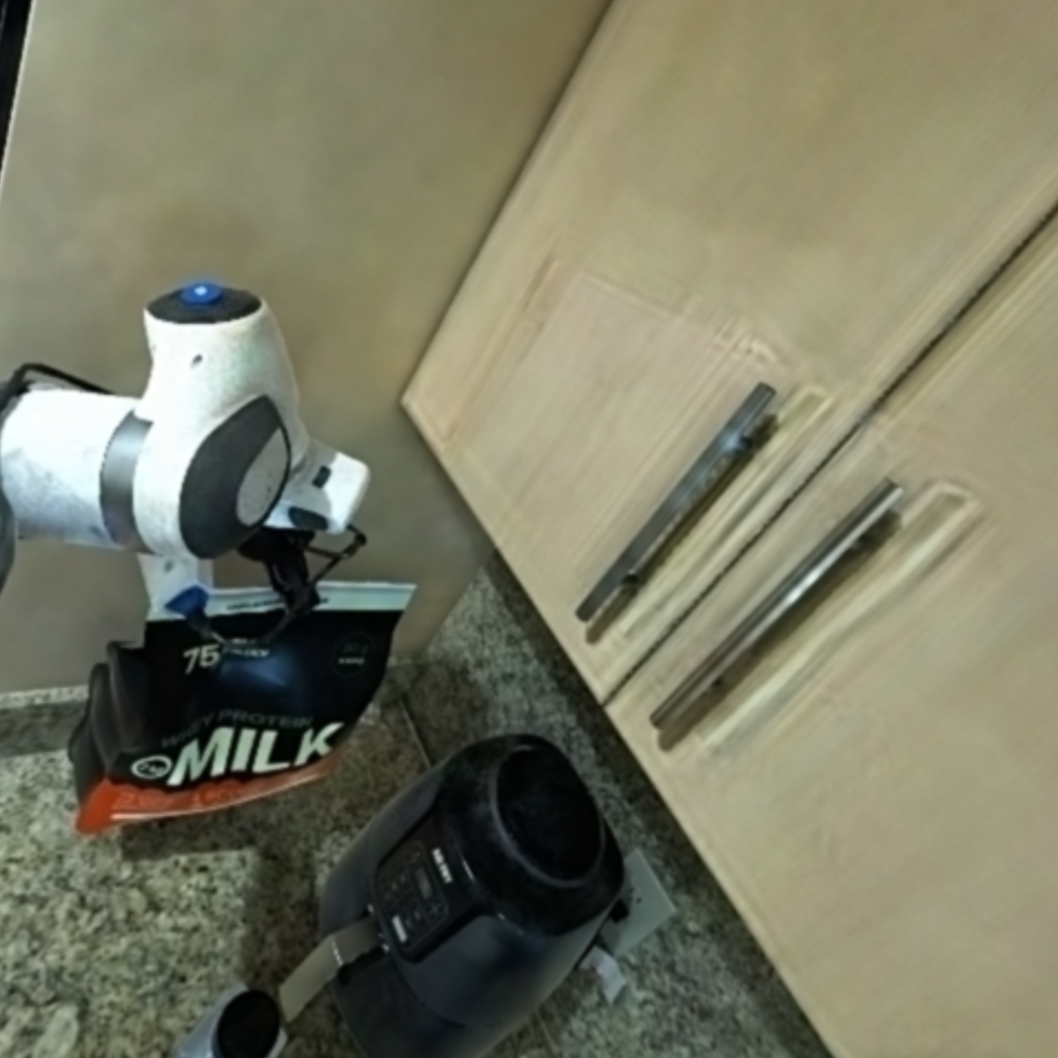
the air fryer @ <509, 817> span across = 10.6 inches.
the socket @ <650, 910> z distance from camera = 29.5 inches.
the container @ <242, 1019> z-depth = 22.3 inches.
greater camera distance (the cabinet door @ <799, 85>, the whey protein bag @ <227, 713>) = The whey protein bag.
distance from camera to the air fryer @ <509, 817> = 26.5 inches.
